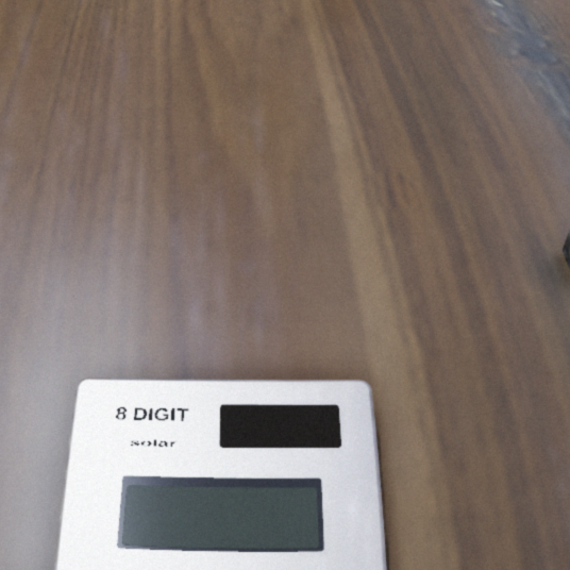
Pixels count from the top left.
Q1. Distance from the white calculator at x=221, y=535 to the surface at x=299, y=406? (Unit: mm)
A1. 28

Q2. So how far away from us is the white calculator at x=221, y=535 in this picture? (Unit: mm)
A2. 104

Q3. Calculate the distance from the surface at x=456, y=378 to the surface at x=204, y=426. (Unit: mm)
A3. 53

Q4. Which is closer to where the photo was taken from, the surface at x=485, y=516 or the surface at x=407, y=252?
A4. surface at x=485, y=516

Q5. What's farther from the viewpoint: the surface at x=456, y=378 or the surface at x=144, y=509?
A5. surface at x=456, y=378

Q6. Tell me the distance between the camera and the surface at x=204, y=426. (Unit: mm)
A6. 116

